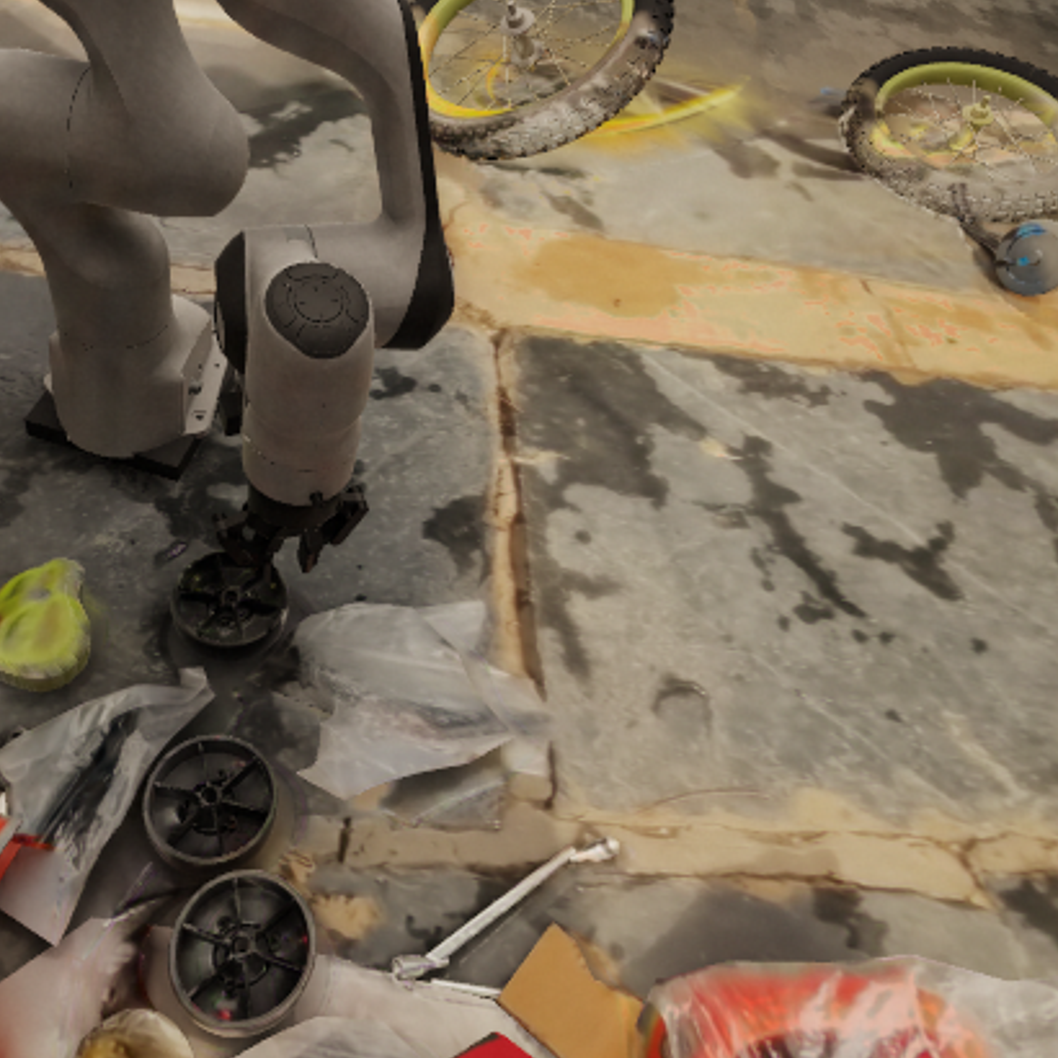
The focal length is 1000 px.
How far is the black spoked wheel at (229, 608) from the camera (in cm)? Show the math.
Real span ≈ 10.8 cm
Edges: (172, 591), (283, 624)
Apparent span = sqrt((283 - 172)^2 + (624 - 591)^2) = 116 px
Depth = focal length * real span / apparent span = 1000 * 10.8 / 116 = 93.1 cm
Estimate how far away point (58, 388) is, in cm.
102.5
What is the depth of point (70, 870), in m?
0.757
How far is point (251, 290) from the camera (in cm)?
69.2
